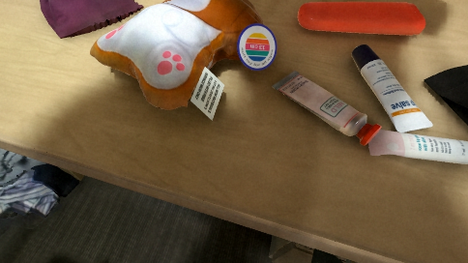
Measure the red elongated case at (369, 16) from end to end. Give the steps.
Actual size ≈ 12.1 cm
Edge pixels: (297, 14), (425, 19)
Size in pixels = √((425 - 297)² + (19 - 14)²) = 128 px
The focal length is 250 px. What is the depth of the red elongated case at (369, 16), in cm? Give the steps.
Depth = focal length × actual size / size in pixels = 250 × 12.1 / 128 = 23.6 cm
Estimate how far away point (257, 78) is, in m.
0.22
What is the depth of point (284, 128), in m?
0.19
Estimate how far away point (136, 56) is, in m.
0.17
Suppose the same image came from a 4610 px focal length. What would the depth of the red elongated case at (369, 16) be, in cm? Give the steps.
Depth = focal length × actual size / size in pixels = 4610 × 12.1 / 128 = 435.8 cm
